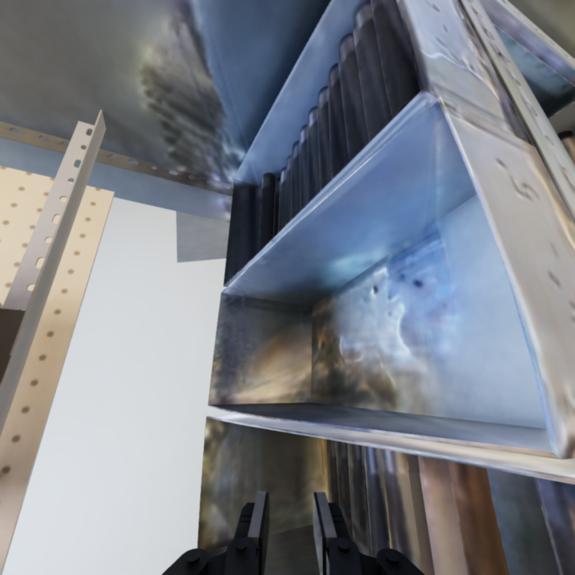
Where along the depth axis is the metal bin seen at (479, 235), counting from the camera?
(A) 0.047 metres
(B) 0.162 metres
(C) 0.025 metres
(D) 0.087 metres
B
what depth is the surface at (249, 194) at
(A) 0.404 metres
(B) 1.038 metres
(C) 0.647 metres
A
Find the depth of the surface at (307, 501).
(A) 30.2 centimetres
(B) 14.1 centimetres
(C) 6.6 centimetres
A
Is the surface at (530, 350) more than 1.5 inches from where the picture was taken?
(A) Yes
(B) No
A
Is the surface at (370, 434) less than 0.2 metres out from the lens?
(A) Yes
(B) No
A
